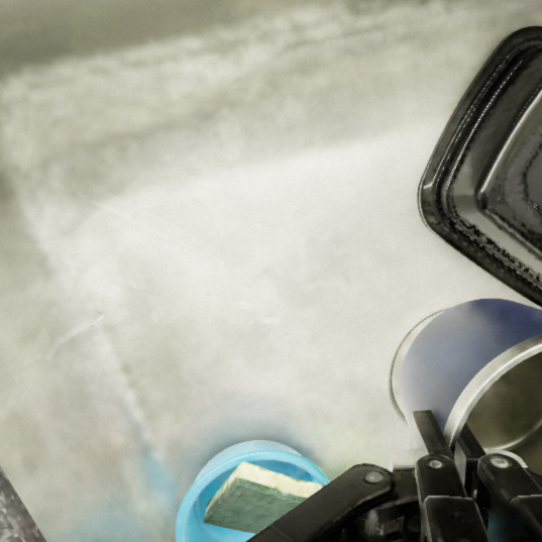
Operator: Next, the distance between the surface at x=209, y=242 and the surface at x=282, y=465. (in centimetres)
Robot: about 18.6 centimetres
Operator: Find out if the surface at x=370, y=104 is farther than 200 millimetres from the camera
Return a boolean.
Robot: true
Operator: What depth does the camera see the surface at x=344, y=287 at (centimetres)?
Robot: about 33.9 centimetres
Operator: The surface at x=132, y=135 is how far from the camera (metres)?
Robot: about 0.318 metres
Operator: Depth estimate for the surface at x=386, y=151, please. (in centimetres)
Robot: about 32.6 centimetres
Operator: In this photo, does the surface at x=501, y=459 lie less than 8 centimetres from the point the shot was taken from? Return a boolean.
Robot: false
